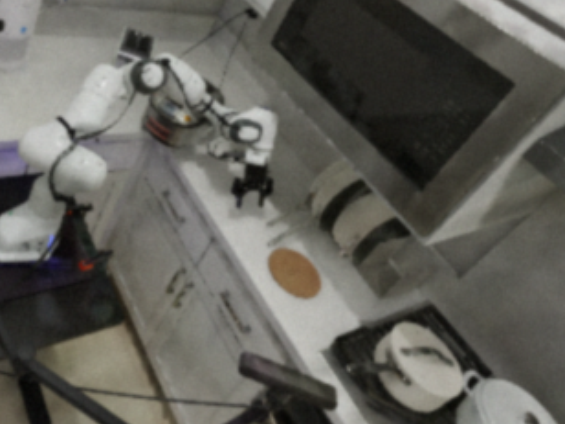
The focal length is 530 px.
extra camera distance point (221, 66) compared to the cream pot near (408, 390): 3.2 feet.
the microwave door near (345, 19) camera depth: 4.7 feet.
true distance the microwave door near (345, 19) to the cream pot near (408, 390): 3.2 feet.
foreground pick, point (213, 184) vs point (554, 68): Point (554, 68).
depth at point (373, 380): 5.8 feet.
point (191, 388) depth: 7.1 feet.
point (340, 410) depth (from camera): 5.4 feet.
